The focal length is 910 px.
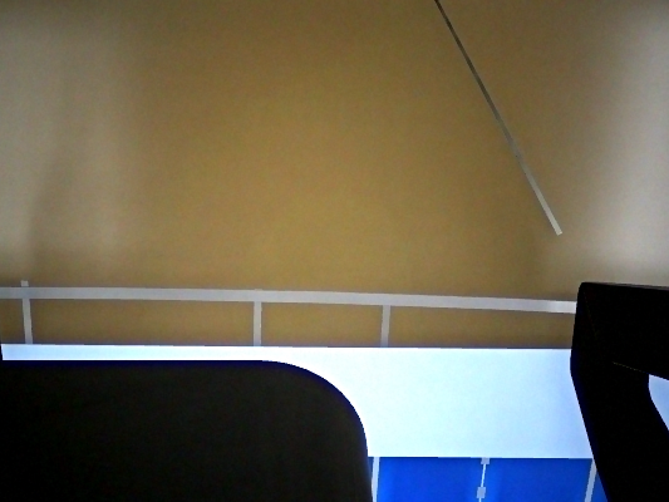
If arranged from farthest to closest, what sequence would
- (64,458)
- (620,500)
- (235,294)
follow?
(235,294)
(620,500)
(64,458)

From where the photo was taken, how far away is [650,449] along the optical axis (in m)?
0.112

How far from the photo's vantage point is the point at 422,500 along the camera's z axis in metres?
0.154

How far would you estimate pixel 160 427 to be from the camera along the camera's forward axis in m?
0.044

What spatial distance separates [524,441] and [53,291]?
3.10 inches

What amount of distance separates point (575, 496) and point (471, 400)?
0.027m

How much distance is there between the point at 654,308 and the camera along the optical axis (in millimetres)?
103

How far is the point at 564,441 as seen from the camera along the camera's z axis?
0.487 feet

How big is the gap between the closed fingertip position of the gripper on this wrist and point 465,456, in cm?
4.1

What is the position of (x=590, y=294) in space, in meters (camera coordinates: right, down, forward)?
(0.035, 0.006, 0.124)

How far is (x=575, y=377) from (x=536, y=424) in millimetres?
19

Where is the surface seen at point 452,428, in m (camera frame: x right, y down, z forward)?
(0.019, 0.029, 0.147)

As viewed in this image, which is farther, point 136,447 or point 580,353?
point 580,353

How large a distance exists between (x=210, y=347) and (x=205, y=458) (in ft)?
0.332

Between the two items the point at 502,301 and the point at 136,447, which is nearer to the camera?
the point at 136,447

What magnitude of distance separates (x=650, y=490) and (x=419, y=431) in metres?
0.046

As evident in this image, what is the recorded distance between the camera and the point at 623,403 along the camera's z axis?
0.118 meters

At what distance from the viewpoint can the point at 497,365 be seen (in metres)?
0.143

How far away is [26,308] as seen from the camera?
140 millimetres

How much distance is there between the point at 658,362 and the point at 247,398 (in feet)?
0.228

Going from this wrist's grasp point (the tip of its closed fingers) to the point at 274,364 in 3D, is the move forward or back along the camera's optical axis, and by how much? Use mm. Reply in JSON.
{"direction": "back", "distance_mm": 82}

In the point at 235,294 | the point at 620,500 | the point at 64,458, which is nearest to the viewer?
the point at 64,458

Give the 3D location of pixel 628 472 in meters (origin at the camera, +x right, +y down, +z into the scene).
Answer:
(0.036, 0.027, 0.111)

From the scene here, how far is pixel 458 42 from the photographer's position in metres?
0.126

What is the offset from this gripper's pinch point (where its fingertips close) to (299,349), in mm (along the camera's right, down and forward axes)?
(2, 4, 11)
